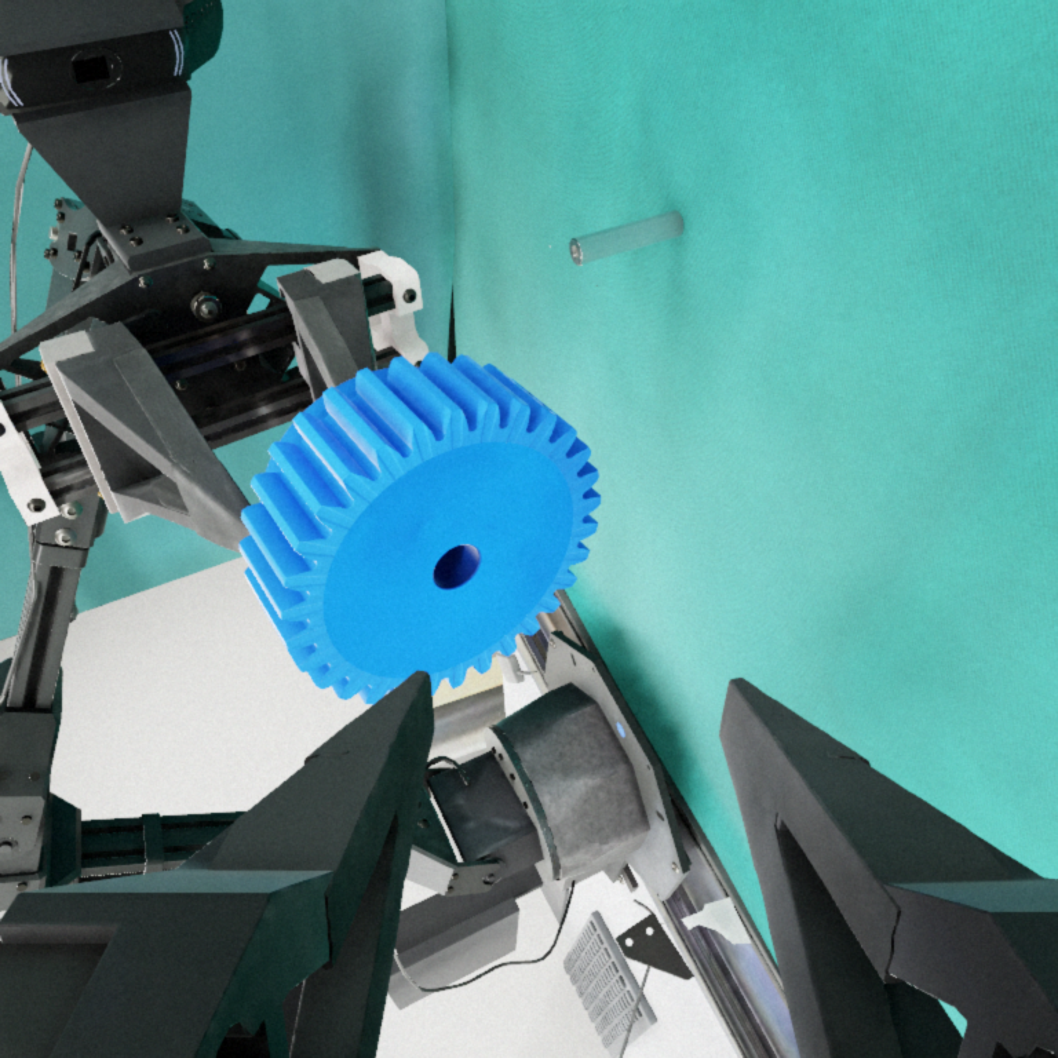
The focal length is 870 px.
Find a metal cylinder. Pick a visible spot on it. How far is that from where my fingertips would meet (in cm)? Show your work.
Where the fingertips would meet: at (576, 732), depth ≈ 15.3 cm
Metal cylinder: at (602, 243), depth ≈ 38.5 cm
Forward = object depth − fingertip depth = 38.5 − 15.3 = 23.2 cm
Right of the fingertips ≈ 2.4 cm
Down from the fingertips ≈ -16.2 cm
Straight-line distance = √(forward² + right² + down²) = √(23.2² + 2.4² + (-16.2)²) = 28.4 cm
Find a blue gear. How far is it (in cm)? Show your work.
Position in the image: (401, 565)
Edge pixels: (279, 639), (551, 410)
Size in pixels = √((551 − 279)² + (639 − 410)²) = 356 px
Real size ≈ 8.9 cm
Distance = focal length × real size ÷ size in pixels = 870 × 8.9 ÷ 356 = 21.8 cm
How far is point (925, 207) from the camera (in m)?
0.272
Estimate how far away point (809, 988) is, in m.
0.118
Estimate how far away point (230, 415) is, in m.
0.306
